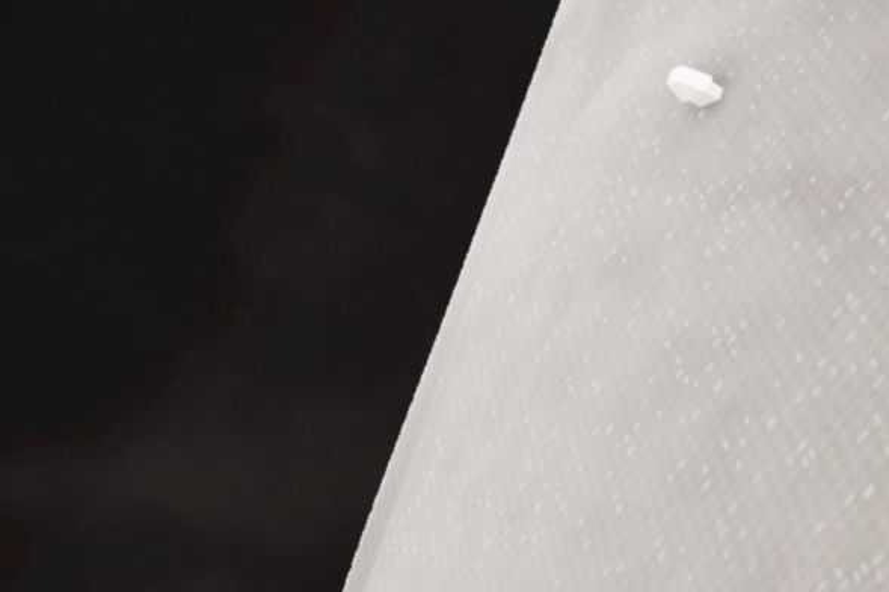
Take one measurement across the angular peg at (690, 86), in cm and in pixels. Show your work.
Actual size: about 2.8 cm
Edge pixels: (668, 78), (719, 97)
Apparent size = sqrt((719 - 668)^2 + (97 - 78)^2) = 54 px
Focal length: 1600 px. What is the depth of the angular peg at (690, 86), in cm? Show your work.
Distance = focal length * actual size / apparent size = 1600 * 2.8 / 54 = 83.0 cm
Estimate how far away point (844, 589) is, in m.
0.576
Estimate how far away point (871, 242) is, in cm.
66.1
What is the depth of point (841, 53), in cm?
75.4
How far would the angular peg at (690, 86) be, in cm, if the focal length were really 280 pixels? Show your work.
Distance = focal length * actual size / apparent size = 280 * 2.8 / 54 = 14.5 cm
